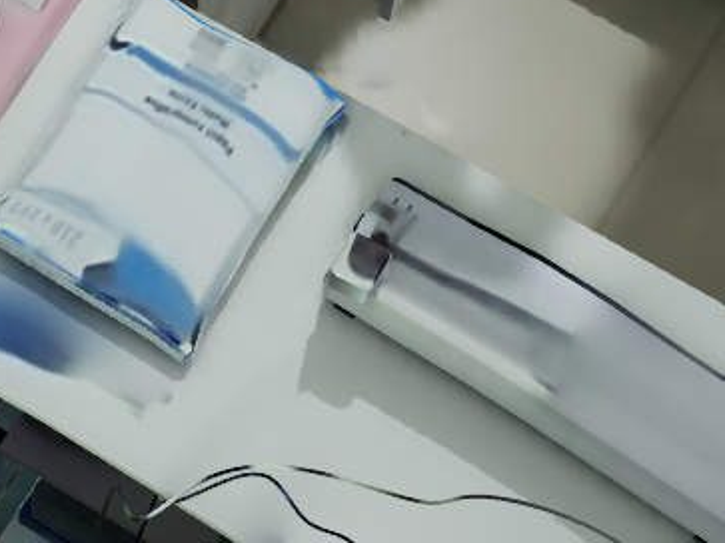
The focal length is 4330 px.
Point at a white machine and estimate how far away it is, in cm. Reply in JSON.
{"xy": [650, 446], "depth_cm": 420.2}
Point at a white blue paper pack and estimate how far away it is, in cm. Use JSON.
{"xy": [172, 196], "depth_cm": 433.6}
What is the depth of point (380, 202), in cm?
430.8
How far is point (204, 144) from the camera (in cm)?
436.1
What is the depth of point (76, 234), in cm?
431.9
